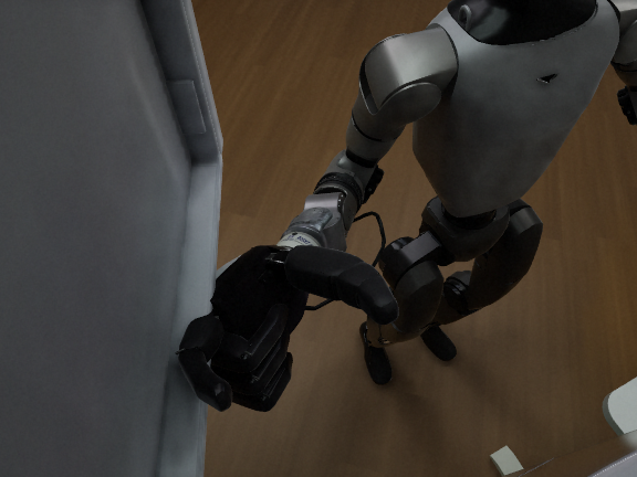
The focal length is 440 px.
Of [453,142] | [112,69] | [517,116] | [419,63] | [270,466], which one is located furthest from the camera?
[270,466]

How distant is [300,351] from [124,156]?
1.247m

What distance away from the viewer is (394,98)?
1.488 ft

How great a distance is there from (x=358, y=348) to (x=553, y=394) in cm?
61.5

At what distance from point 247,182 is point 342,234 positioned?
1411 millimetres

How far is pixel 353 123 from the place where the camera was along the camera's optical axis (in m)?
0.542

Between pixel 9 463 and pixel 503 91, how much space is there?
0.487m

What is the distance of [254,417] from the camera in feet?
4.292

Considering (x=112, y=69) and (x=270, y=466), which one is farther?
(x=270, y=466)

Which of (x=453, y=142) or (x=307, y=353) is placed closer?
(x=453, y=142)

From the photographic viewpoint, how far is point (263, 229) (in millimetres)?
1699

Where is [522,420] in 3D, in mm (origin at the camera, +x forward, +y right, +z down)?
(1288, 609, 543)

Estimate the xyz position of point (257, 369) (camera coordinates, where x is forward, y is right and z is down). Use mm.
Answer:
(319, -43, 94)

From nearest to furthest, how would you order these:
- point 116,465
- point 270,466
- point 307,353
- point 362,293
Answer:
point 116,465 < point 362,293 < point 270,466 < point 307,353

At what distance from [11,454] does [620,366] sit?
5.475 ft

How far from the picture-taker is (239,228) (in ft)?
5.586

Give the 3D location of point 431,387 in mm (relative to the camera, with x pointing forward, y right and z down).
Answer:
(1348, 352, 460)

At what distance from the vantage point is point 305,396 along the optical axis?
4.394 feet

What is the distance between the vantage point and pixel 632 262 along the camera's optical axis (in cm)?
159.5

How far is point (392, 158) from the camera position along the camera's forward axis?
1.909 m

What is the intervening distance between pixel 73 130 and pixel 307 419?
4.122 ft

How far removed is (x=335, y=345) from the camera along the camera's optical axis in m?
1.431

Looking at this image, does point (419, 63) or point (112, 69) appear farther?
point (419, 63)
